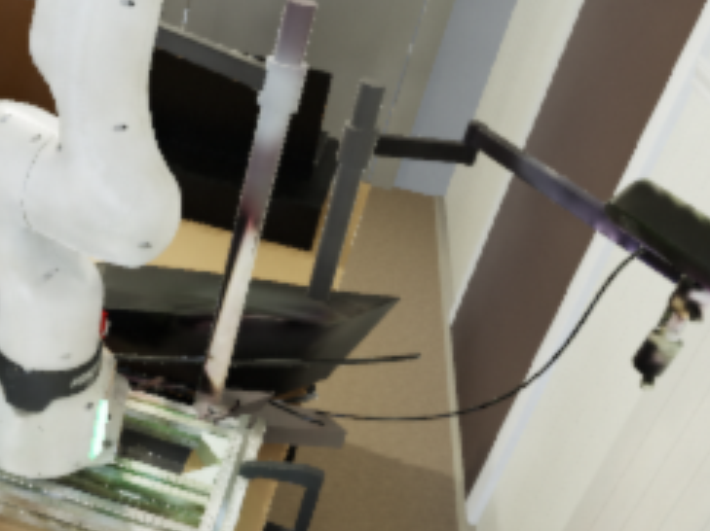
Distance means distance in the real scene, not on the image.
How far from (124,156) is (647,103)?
4.594ft

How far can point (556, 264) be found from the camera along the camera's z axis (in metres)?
2.212

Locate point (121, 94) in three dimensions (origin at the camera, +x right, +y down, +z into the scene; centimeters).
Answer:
(-20.6, -15.1, 78.6)

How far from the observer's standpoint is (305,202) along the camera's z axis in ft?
5.394

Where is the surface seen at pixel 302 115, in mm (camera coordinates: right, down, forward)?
(-97, -265, 1630)

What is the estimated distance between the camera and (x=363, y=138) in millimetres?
1131

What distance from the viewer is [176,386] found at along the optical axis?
3.892ft

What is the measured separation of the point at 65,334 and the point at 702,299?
0.565 meters

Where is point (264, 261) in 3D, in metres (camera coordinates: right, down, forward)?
(-0.163, -0.008, 1.613)

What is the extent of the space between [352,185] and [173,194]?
38.4 centimetres

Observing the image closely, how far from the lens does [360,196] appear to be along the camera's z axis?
1.942 m

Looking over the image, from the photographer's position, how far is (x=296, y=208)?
64.44 inches

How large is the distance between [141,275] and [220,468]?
320mm

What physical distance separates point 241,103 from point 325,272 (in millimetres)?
532

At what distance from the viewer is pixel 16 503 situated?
953 mm

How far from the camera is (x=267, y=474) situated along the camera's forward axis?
3.476 ft

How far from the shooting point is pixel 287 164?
170.5 cm
